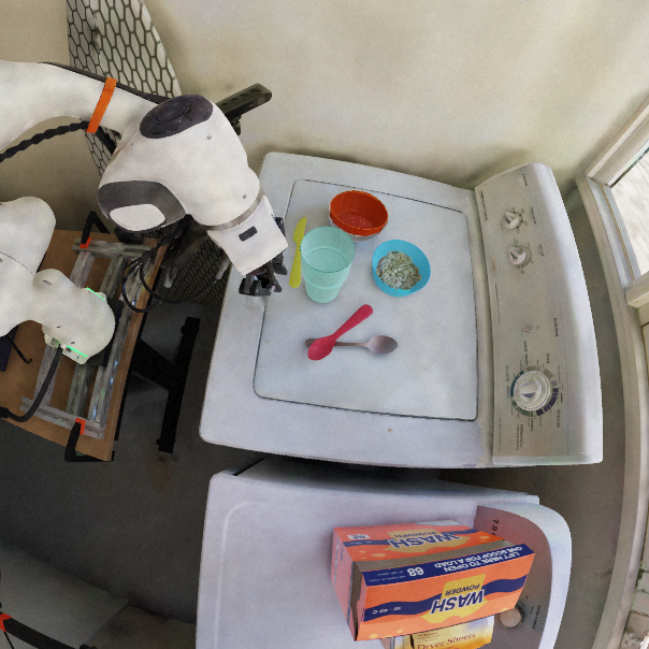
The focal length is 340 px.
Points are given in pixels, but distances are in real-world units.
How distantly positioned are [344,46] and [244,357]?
0.660m

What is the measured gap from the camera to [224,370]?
593mm

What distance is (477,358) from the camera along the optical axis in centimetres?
65.3

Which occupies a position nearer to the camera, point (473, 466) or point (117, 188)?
point (117, 188)

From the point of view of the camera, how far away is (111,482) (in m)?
1.243

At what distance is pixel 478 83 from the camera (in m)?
0.557

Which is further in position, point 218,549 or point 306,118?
point 306,118

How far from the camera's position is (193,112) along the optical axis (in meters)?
0.243

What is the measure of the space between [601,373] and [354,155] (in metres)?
0.842

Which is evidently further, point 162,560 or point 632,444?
point 162,560

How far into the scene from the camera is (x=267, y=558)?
485 millimetres

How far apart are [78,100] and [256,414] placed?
544 millimetres

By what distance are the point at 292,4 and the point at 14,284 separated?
70.2cm

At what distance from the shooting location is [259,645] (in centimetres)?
41.7

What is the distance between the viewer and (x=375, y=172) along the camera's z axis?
794 millimetres

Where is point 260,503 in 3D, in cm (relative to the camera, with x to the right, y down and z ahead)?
(-11.0, 30.3, 51.8)

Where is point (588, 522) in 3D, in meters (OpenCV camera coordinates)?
(0.612, 0.461, 0.528)
